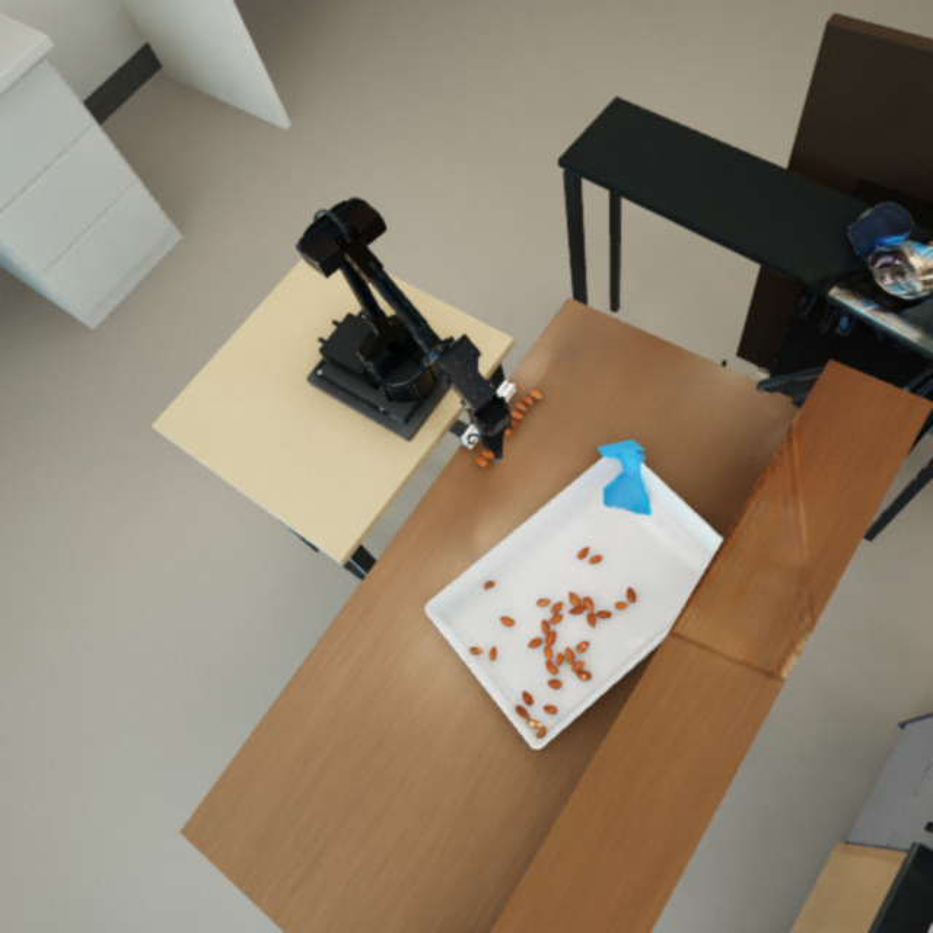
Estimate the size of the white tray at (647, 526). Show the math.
Actual size ≈ 37.7 cm
Edge pixels: (478, 679), (680, 499)
Apparent size = √((680 - 478)² + (679 - 499)²) = 271 px
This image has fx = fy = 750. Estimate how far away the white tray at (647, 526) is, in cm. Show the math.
Depth = focal length × actual size / apparent size = 750 × 37.7 / 271 = 104.3 cm
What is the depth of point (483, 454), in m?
1.17
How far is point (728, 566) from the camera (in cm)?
92.2
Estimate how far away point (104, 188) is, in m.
2.22
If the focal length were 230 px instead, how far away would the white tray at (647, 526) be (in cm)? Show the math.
Depth = focal length × actual size / apparent size = 230 × 37.7 / 271 = 32.0 cm
